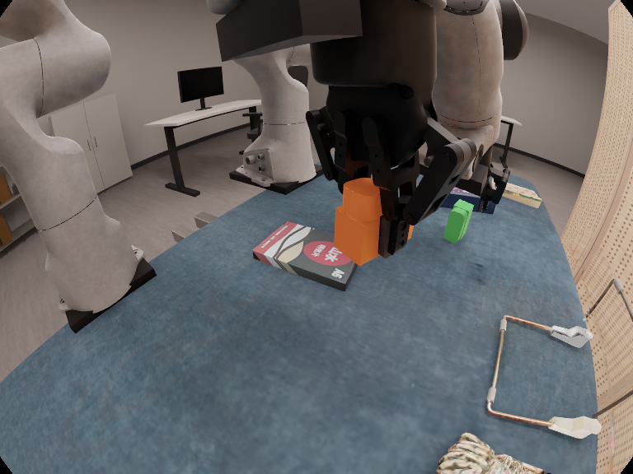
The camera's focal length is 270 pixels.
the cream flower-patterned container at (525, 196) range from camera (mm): 570
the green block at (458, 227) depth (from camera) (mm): 415
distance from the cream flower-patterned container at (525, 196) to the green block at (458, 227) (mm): 378
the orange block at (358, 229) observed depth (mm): 181
